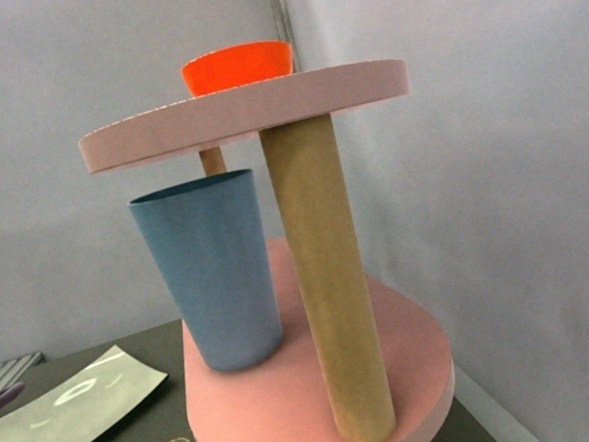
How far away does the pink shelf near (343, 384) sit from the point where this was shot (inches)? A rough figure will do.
6 in
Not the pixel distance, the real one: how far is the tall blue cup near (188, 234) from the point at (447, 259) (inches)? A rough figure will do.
13 in
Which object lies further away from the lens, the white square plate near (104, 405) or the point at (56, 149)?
the point at (56, 149)
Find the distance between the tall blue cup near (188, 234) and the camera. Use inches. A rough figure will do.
8 in
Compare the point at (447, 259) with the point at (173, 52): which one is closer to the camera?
the point at (447, 259)
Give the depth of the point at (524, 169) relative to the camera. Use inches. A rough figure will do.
11 in
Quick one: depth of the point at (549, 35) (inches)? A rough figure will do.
9 in
